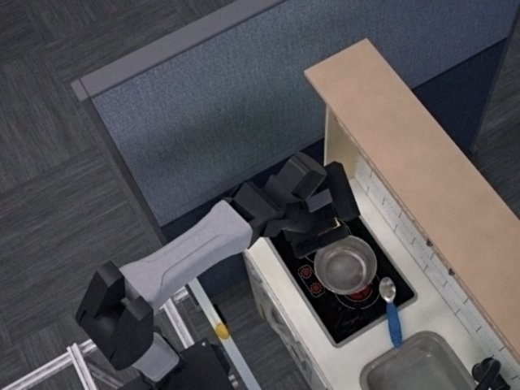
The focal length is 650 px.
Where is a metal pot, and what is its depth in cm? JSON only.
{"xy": [350, 268], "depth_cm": 129.1}
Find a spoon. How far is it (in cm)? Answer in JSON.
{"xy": [387, 285], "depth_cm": 126.9}
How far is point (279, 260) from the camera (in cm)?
130.9
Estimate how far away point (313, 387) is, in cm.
156.0
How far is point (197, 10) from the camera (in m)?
2.470
